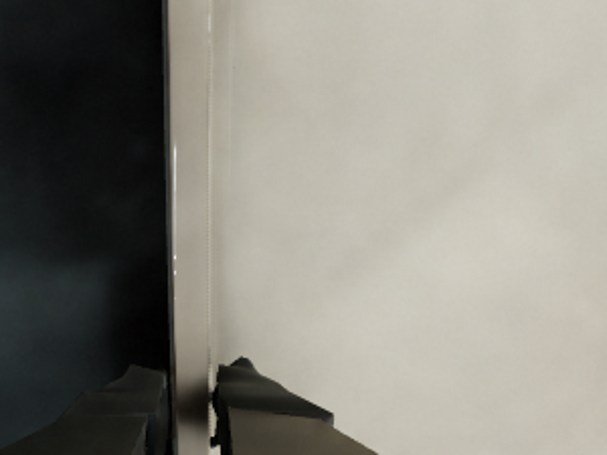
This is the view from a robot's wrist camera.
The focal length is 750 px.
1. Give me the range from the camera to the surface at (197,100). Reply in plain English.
The depth is 4.1 in.
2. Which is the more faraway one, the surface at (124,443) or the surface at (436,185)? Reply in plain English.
Probably the surface at (436,185).
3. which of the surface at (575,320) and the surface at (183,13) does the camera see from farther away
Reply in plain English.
The surface at (575,320) is farther.
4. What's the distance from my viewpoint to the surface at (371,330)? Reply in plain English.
Roughly 6.0 in.
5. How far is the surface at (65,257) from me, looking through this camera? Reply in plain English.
Looks like 5.8 in.
